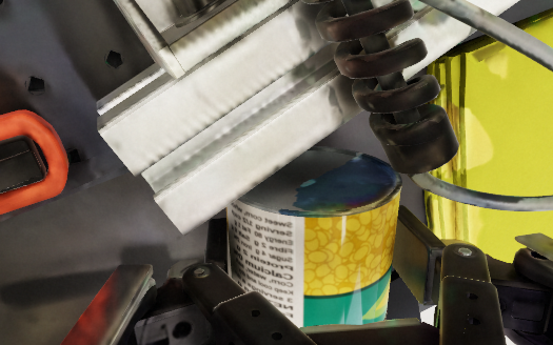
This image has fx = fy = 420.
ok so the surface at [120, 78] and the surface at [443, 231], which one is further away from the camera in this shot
The surface at [443, 231]
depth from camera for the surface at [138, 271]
11.0 cm
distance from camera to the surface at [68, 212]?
15.7 cm
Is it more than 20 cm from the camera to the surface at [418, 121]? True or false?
False
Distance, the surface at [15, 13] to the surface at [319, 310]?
13.1 cm
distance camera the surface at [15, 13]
12.0 cm
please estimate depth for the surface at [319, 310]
13.8 cm
